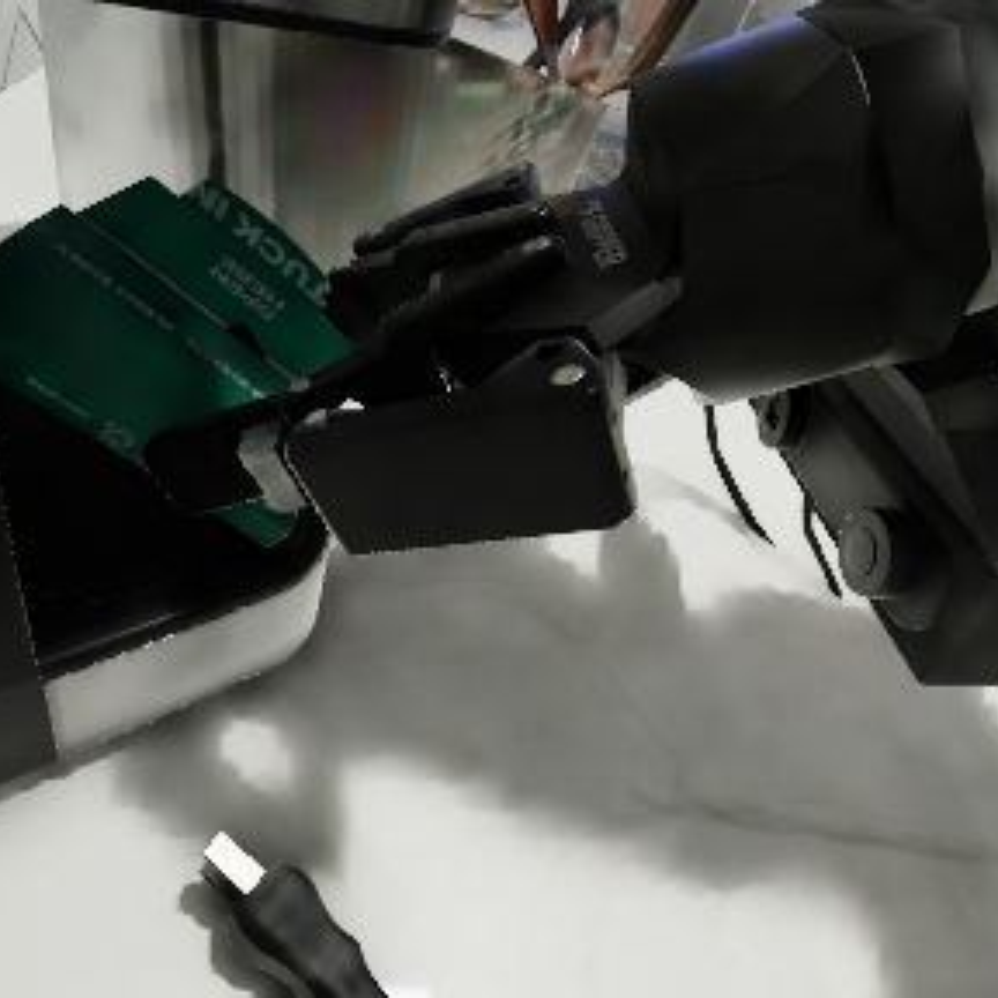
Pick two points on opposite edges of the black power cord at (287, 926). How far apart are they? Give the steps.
Actual size ≈ 2.0 cm
Opposite edges: (243, 959), (321, 902)
Apparent size = √((321 - 243)² + (959 - 902)²) = 97 px
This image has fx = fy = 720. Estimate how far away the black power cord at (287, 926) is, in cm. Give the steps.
Depth = focal length · actual size / apparent size = 720 · 2.0 / 97 = 14.8 cm
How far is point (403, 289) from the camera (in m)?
0.190
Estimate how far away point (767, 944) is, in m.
0.198
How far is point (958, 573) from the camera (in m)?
0.153
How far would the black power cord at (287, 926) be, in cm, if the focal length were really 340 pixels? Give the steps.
Depth = focal length · actual size / apparent size = 340 · 2.0 / 97 = 7.0 cm
